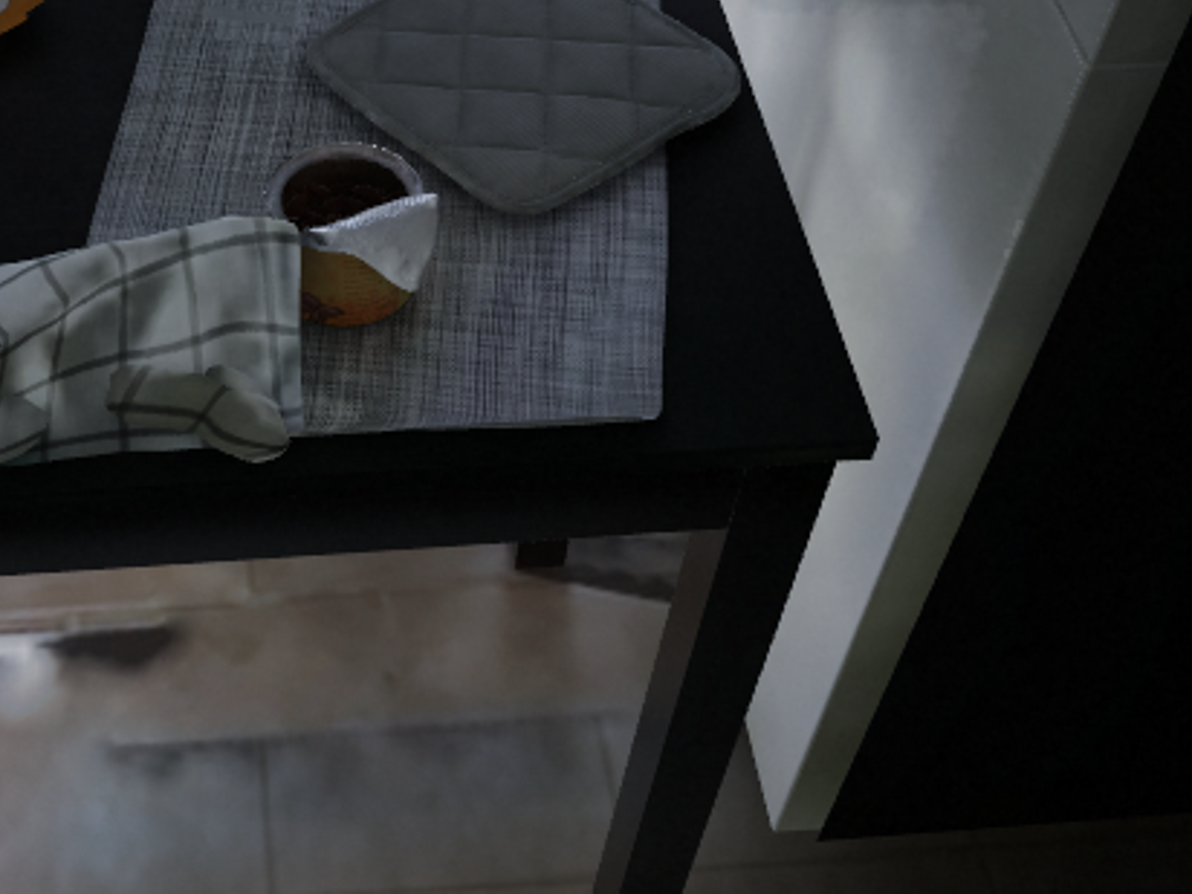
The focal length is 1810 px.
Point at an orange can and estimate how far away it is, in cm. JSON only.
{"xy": [360, 284], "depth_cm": 96.7}
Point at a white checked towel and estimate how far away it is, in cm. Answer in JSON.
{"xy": [177, 371], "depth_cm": 90.8}
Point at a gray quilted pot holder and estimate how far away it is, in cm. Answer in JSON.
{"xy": [510, 108], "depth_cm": 109.8}
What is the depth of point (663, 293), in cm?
101.1
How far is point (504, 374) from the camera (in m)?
0.972
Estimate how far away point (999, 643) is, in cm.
134.9
